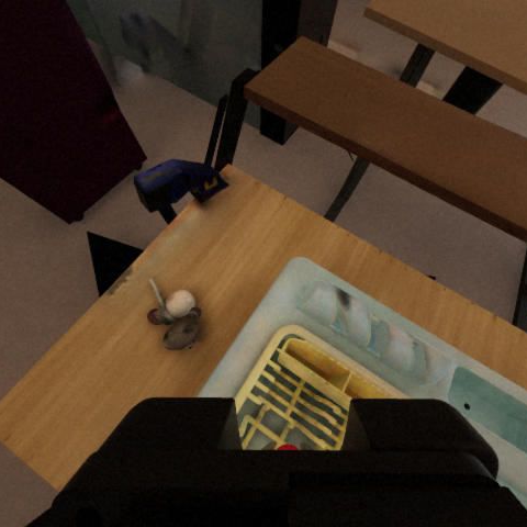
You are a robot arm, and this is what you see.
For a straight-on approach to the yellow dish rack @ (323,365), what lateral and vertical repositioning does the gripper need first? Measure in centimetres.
right 3.2 centimeters, then up 0.7 centimeters
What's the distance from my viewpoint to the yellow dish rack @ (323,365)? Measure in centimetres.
19.4 centimeters
